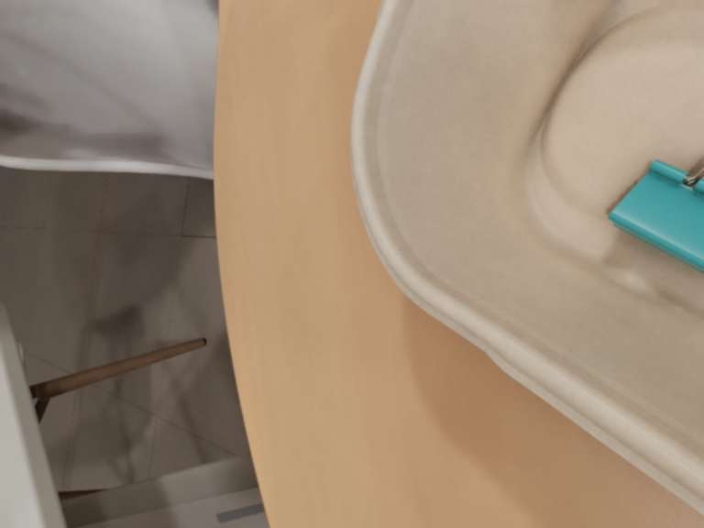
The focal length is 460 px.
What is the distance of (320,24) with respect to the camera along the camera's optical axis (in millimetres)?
181

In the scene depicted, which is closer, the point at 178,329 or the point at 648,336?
the point at 648,336

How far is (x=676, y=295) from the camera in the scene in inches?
3.99

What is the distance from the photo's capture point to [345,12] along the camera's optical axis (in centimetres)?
17.4

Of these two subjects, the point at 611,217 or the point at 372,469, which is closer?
the point at 611,217

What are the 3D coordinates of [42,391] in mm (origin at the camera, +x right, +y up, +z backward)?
(-744, -308, -1114)

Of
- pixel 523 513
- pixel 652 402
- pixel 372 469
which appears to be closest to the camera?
pixel 652 402

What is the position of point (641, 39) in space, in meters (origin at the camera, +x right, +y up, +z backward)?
(0.069, 0.053, -0.110)

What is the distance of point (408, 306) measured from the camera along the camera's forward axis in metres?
0.144

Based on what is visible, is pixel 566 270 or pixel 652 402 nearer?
pixel 652 402

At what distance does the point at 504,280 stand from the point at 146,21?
50.0 cm

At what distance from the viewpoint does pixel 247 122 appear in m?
0.203

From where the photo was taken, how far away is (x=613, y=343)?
0.079 metres

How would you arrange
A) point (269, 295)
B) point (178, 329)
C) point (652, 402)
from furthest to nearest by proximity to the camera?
point (178, 329)
point (269, 295)
point (652, 402)

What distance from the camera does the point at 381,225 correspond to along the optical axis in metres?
0.088

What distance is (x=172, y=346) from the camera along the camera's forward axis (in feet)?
4.445

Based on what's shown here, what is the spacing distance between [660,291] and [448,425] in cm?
6.4

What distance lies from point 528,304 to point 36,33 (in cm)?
45.5

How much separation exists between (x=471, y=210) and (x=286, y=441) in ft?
0.364

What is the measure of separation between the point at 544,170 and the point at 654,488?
0.256 ft

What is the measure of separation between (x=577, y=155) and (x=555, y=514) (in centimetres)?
8.9

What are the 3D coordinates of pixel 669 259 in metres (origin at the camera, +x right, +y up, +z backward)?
(0.071, 0.001, -0.103)

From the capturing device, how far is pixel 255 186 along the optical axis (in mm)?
195
